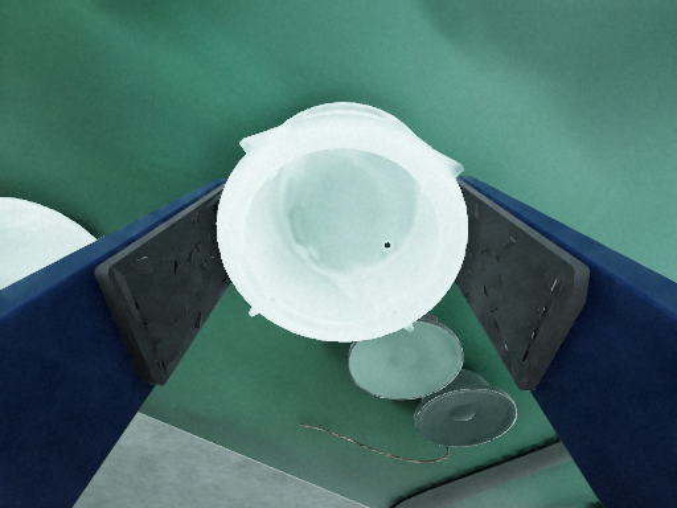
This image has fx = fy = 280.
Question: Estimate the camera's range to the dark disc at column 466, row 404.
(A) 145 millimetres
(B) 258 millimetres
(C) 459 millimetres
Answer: (A)

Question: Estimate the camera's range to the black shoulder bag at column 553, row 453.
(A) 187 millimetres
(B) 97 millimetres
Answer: (A)

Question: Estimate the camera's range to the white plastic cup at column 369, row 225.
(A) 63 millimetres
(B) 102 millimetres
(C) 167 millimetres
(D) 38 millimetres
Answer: (B)

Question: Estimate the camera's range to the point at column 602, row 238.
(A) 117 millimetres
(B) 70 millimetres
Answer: (A)

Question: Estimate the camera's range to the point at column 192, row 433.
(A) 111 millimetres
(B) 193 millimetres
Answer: (B)

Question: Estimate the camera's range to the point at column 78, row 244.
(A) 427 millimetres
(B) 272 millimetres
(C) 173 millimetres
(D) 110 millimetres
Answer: (D)

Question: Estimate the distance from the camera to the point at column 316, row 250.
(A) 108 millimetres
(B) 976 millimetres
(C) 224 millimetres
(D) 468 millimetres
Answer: (A)

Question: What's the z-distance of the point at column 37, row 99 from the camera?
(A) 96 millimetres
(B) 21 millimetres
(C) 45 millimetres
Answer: (A)

